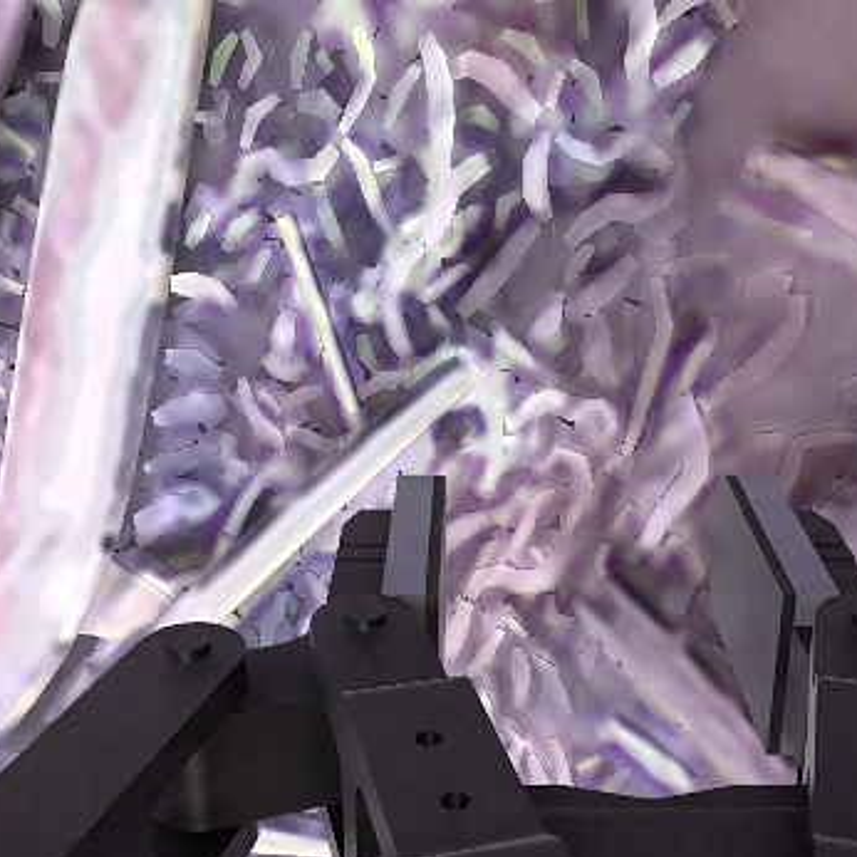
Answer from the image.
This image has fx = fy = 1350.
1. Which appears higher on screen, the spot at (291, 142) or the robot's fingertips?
the spot at (291, 142)
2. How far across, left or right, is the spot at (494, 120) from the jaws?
10 mm left
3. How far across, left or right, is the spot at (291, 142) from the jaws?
54 mm left
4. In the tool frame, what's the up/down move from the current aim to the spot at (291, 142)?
32 mm up
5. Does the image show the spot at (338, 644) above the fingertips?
no
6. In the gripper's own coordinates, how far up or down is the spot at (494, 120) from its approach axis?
40 mm up
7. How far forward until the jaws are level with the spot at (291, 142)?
134 mm
